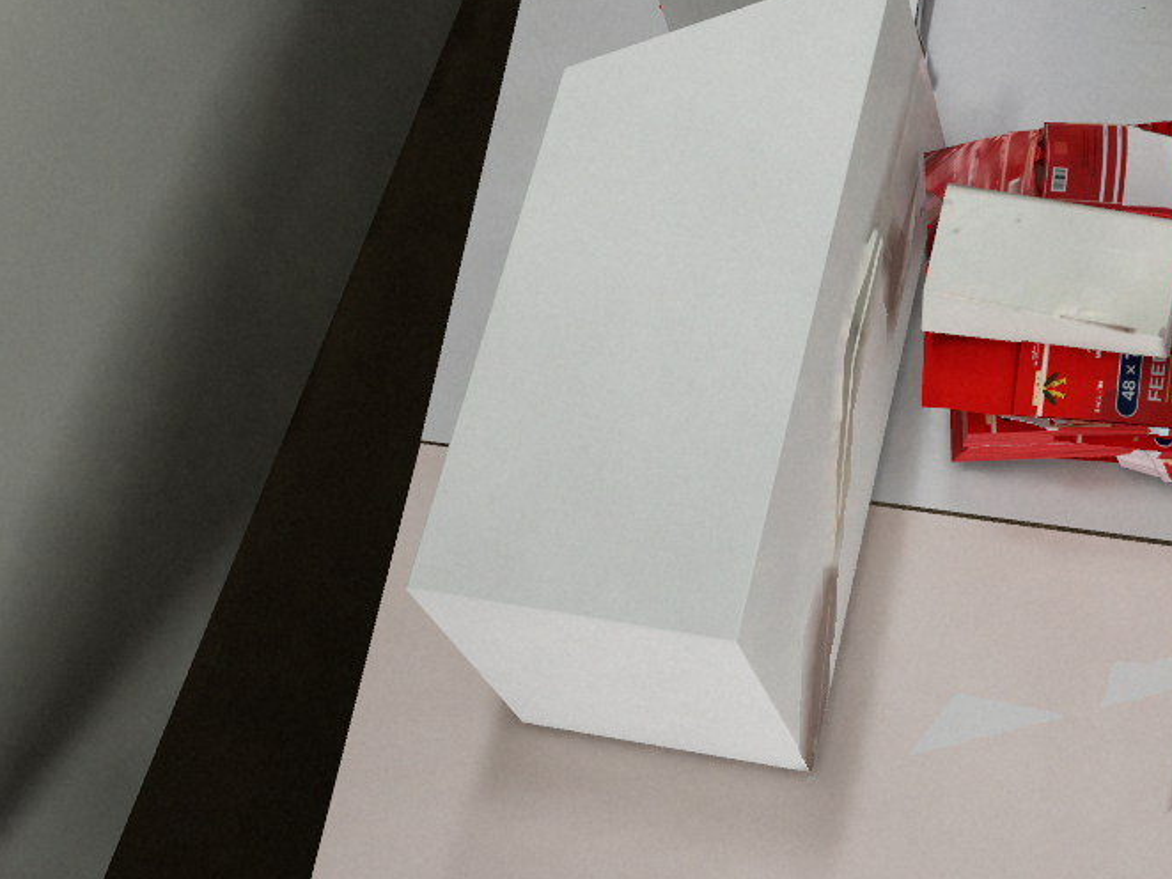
How long does the large white box @ x=632, y=401 measure from end to end? [metres]
0.74
